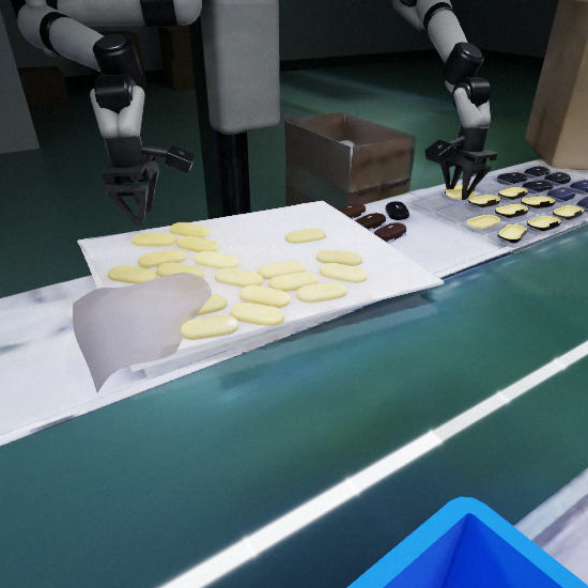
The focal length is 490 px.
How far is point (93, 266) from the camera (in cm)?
84.0
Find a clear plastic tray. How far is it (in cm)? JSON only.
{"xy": [446, 211], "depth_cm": 113.0}
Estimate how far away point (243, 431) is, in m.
0.582
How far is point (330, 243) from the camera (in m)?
0.926
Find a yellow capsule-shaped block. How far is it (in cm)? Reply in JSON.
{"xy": [137, 242], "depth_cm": 89.9}
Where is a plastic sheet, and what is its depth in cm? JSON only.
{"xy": [153, 304], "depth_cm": 71.8}
